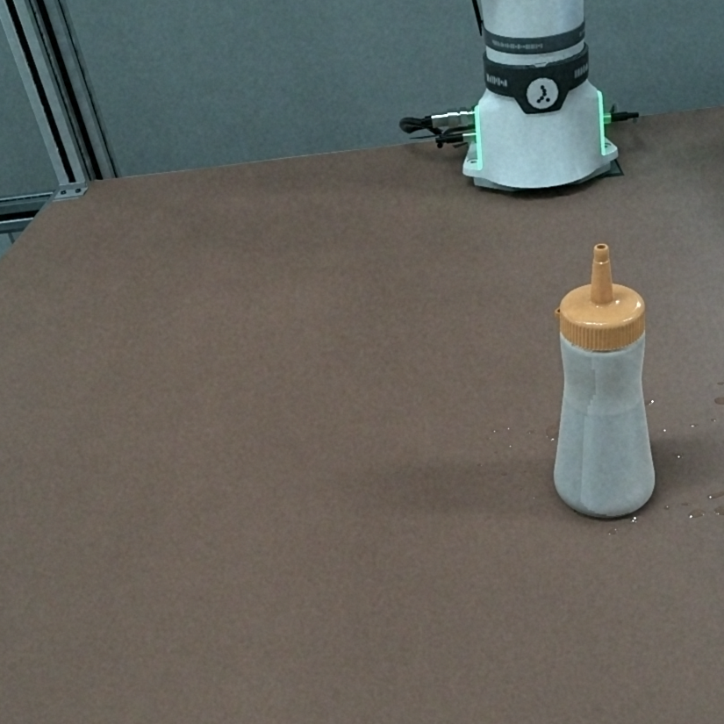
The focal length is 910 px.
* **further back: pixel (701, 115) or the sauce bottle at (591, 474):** Pixel (701, 115)
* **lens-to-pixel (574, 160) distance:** 103.9 centimeters
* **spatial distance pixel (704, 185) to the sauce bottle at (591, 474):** 55.0 centimeters
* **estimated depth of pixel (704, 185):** 102.6 centimeters
